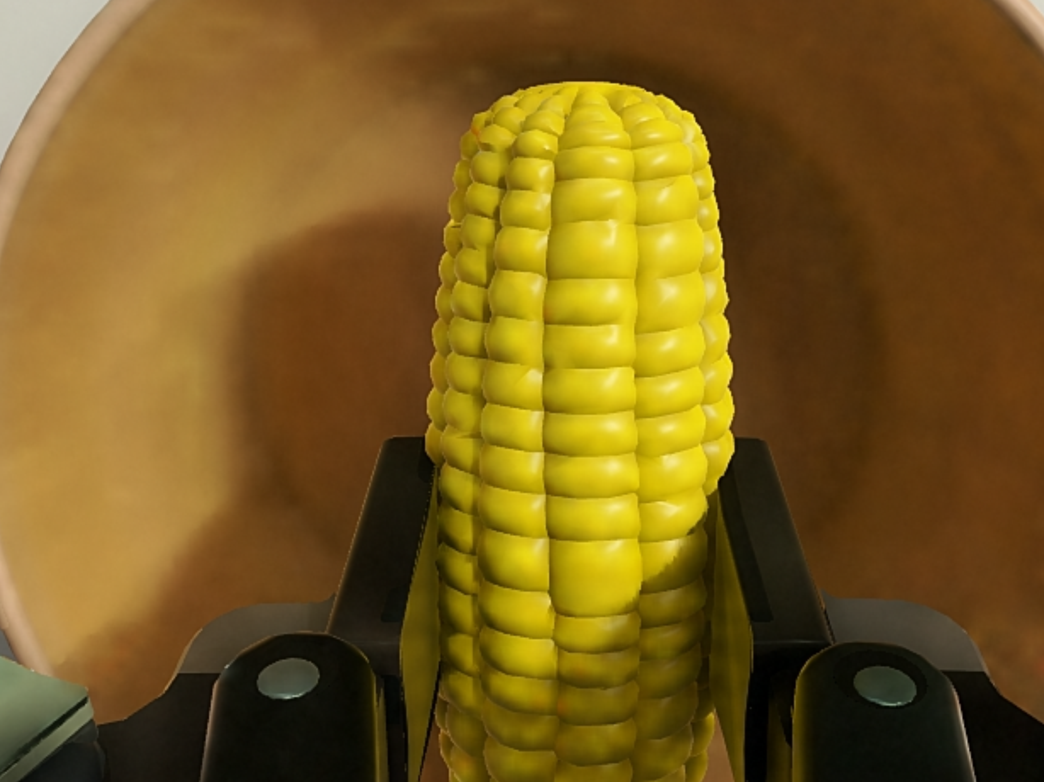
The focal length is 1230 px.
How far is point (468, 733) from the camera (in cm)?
12.5
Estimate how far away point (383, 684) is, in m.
0.100
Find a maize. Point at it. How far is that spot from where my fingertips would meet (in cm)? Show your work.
Where the fingertips would meet: pixel (577, 515), depth ≈ 13.8 cm
Maize: pixel (616, 225), depth ≈ 11.1 cm
Forward = object depth - fingertip depth = 11.1 - 13.8 = -2.7 cm
Right of the fingertips ≈ 0.3 cm
Down from the fingertips ≈ -2.9 cm
Distance = √(forward² + right² + down²) = √((-2.7)² + 0.3² + (-2.9)²) = 4.0 cm
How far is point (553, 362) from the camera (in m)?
0.113
